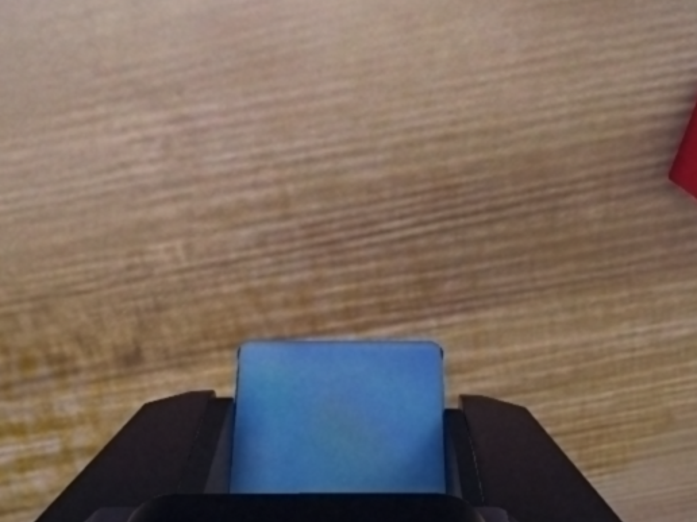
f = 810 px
(1) Depth reading at the surface at column 442, row 34?
Solution: around 207 millimetres
(2) Who is nearer to the camera, the surface at column 696, row 22 or the surface at column 53, row 306?
Solution: the surface at column 696, row 22
(3) What distance is there between the surface at column 585, row 196 and the surface at column 442, row 34?
Solution: around 60 millimetres
(4) Compare the depth of the surface at column 685, row 254 and the surface at column 403, row 461. Which is farther?
Solution: the surface at column 685, row 254
(5) depth of the surface at column 504, row 58
Solution: around 208 millimetres
(6) How much distance separates the camera from the surface at column 585, row 196?
Solution: around 221 millimetres
